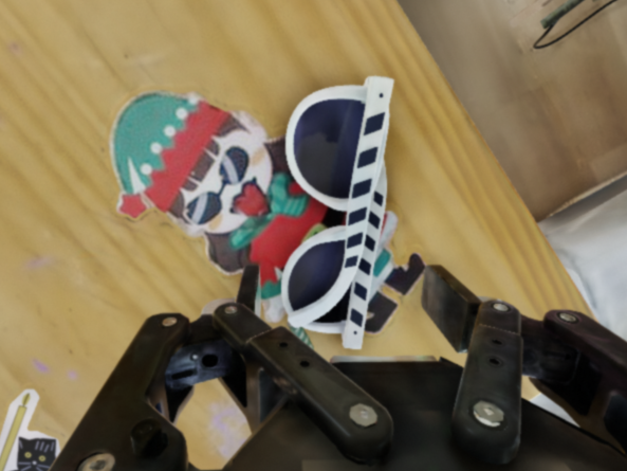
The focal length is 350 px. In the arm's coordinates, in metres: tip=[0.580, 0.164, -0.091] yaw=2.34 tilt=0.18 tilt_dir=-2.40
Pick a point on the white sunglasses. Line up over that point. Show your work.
White sunglasses: at (338, 181)
Going straight down, the gripper lands at: (336, 273)
Error right in the image ≈ -0.001 m
Error up in the image ≈ 0.045 m
Image right, in the arm's axes = (cos(yaw), sin(yaw)) = (cos(2.34), sin(2.34)) = (-0.696, 0.718)
Image up, in the arm's axes = (-sin(yaw), cos(yaw)) = (-0.718, -0.696)
Move = error right × image right + error up × image up = -0.001 × (-0.696, 0.718) + 0.045 × (-0.718, -0.696) = (-0.032, -0.032) m
New position = tip + move = (0.580, 0.164) + (-0.032, -0.032) = (0.548, 0.132) m
Distance to move = √((-0.032)² + (-0.032)²) = 0.045 m
Lined up before the move (within 0.02 m)? 0.045 ≥ 0.02, so no
